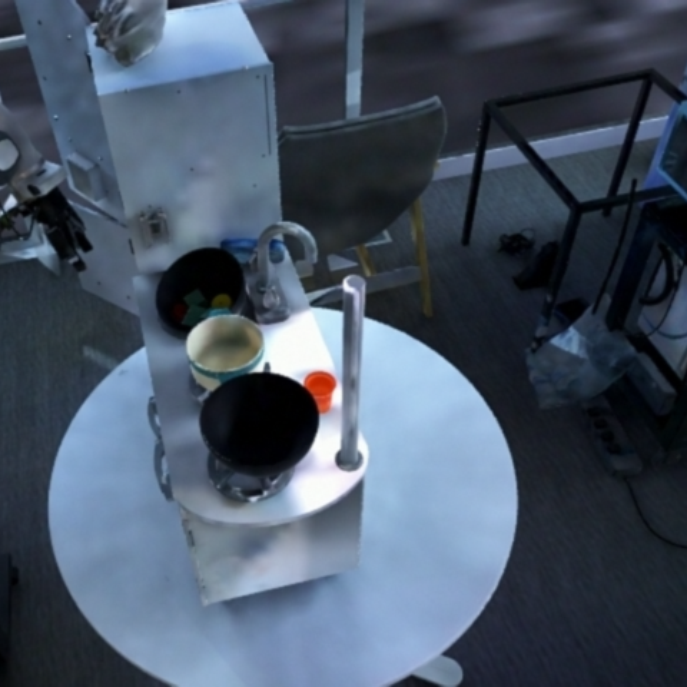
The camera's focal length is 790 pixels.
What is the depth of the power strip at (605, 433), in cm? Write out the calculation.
Actual span ≈ 28.3 cm
Endpoints: (587, 399), (629, 475)
Span in pixels = √((629 - 587)² + (475 - 399)²) = 87 px
Depth = focal length · actual span / span in pixels = 790 · 28.3 / 87 = 257.0 cm
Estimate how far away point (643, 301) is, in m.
2.425
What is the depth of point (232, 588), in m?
1.424
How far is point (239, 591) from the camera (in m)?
1.437
